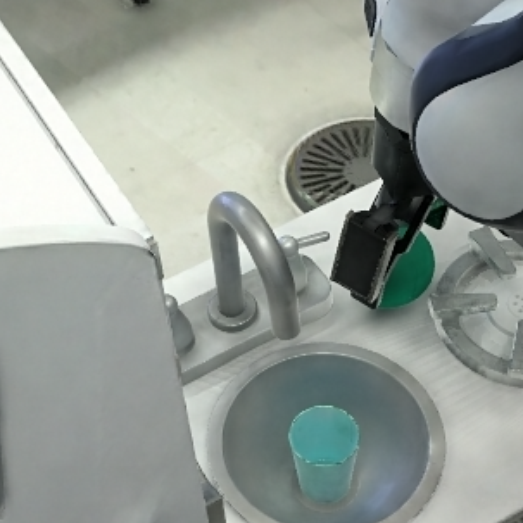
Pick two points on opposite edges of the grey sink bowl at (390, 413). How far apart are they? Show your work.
Physical size ≈ 16.3 cm
Opposite edges: (207, 445), (444, 445)
Apparent size = 444 − 207 = 237 px
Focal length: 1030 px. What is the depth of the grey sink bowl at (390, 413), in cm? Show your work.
Distance = focal length × physical size / apparent size = 1030 × 16.3 / 237 = 70.8 cm
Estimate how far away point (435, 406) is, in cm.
72.2
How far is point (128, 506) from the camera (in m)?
0.431
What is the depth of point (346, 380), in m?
0.771
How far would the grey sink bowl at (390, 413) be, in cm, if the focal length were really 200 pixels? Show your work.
Distance = focal length × physical size / apparent size = 200 × 16.3 / 237 = 13.8 cm
